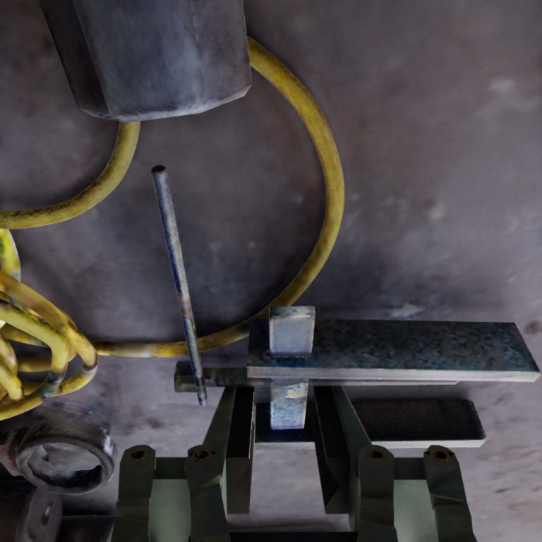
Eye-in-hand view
From the camera's viewpoint, the closer of the steel ring spanner seen at (18, 454) and the yellow extension cord seen at (12, 291) is the yellow extension cord.
Comparing how far the point at (523, 60) and the steel gear puller seen at (273, 361) are from the camera, the nearer is the point at (523, 60).
The point at (322, 49) lies at roughly 13.3 centimetres from the camera.
The actual distance between the steel gear puller seen at (273, 361) and the yellow extension cord seen at (12, 291) is close to 9.4 centimetres.
Along the camera's viewing axis, the point at (94, 438) is 21.0 centimetres out.
The point at (355, 483) sits 14.1 centimetres from the camera.
From the look of it, the point at (42, 109) is 14.3 centimetres from the camera.
In camera coordinates, the point at (61, 253) has a depth of 17.5 centimetres.
